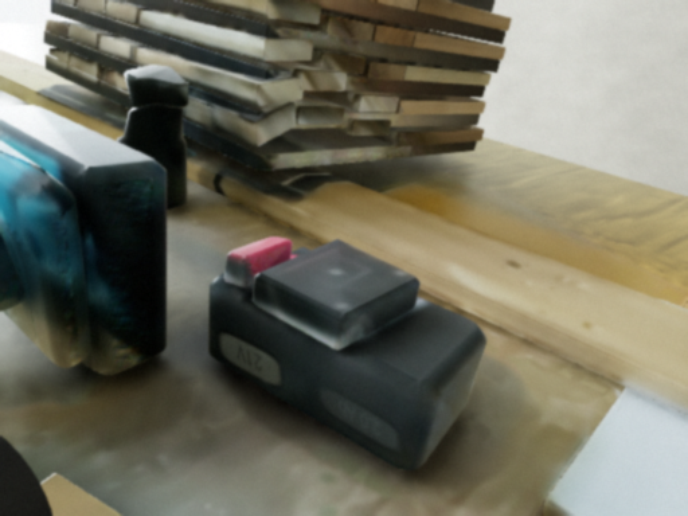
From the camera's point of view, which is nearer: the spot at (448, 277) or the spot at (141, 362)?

The spot at (141, 362) is in front.

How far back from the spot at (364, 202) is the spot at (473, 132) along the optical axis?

My estimate is 0.189 m.

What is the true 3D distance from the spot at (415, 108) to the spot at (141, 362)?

~0.337 m

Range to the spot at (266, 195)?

Looks like 0.397 m.

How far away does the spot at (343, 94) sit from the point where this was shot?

Roughly 0.447 m from the viewpoint.

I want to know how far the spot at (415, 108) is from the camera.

0.496 m, roughly.

